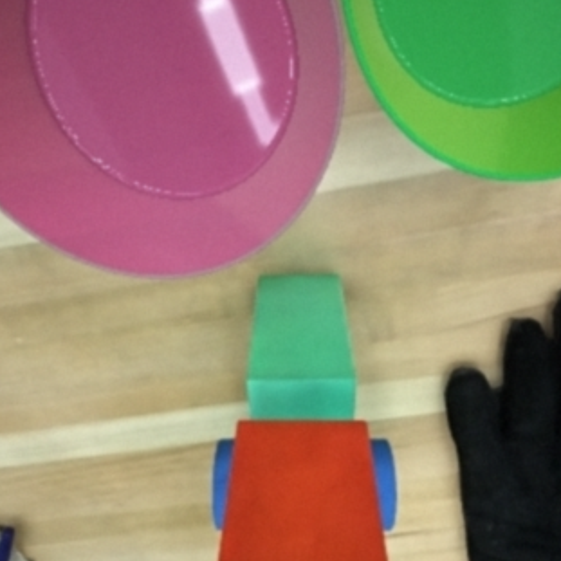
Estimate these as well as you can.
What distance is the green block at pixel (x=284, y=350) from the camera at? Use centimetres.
Approx. 17.6 cm
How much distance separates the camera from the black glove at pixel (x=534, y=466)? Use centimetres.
Approx. 26.4 cm
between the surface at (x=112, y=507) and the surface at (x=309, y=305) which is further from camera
The surface at (x=112, y=507)
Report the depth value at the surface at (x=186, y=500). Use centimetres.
Approx. 30.5 cm
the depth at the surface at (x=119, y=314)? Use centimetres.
Approx. 24.1 cm
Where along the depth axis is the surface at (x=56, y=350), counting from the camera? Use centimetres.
Approx. 25.2 cm
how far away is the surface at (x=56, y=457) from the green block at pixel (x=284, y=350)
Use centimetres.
Approx. 19.2 cm
